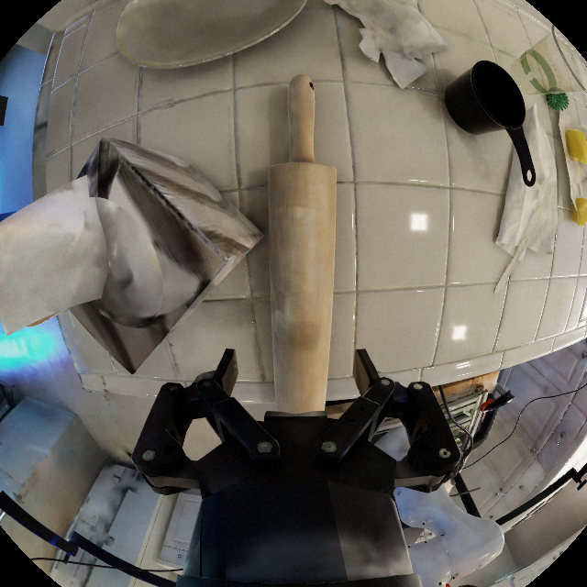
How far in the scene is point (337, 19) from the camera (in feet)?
0.536

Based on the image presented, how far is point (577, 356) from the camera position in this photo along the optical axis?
69.2 centimetres

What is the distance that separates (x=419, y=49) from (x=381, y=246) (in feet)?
0.801

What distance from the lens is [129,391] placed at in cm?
31.4

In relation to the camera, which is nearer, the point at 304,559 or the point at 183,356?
the point at 304,559

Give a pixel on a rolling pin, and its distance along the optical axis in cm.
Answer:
[302,327], 21.5 cm

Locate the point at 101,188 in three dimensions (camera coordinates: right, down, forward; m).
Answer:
(-0.107, -0.059, 0.107)

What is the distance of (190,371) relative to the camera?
11.84 inches

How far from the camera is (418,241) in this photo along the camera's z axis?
24.7 centimetres

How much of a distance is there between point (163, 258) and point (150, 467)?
10.0 centimetres

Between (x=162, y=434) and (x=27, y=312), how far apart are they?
4.21 inches

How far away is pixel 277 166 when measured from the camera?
18.0 centimetres

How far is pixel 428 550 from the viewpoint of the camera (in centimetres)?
23.4

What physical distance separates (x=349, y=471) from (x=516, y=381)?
184.5cm

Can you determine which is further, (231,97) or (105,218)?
(231,97)

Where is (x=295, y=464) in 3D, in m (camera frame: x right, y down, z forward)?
(0.001, 0.067, 0.086)

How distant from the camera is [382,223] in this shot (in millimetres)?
242

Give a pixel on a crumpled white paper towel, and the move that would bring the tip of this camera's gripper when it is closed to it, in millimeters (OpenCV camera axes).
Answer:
[512,227], offset (263, -124, 36)

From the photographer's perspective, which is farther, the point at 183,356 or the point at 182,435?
the point at 183,356

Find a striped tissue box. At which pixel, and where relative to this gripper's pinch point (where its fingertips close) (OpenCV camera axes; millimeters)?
[181, 224], offset (-57, -78, -73)

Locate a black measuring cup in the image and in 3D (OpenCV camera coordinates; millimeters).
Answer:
(494, 101), at (230, -219, 170)
